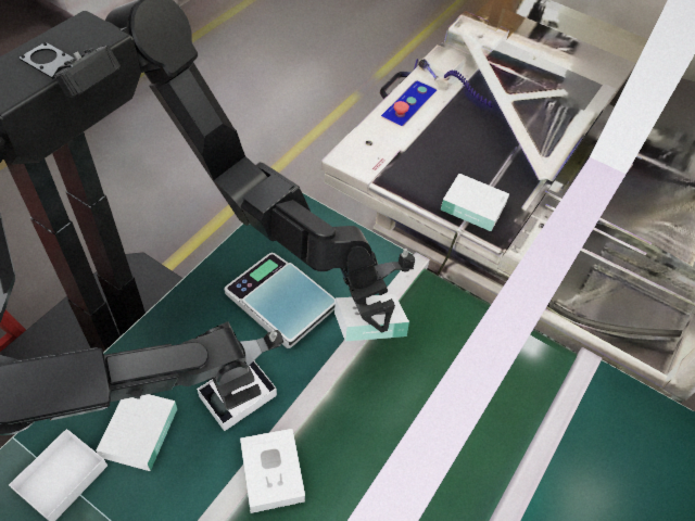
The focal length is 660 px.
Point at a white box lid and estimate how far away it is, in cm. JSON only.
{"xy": [65, 471], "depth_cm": 119.3}
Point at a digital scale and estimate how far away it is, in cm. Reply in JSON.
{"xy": [288, 310], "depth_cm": 138.9}
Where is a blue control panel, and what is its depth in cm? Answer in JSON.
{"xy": [412, 91], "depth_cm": 179.2}
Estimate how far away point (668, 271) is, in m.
1.75
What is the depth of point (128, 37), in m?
1.08
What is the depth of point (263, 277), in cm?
145.1
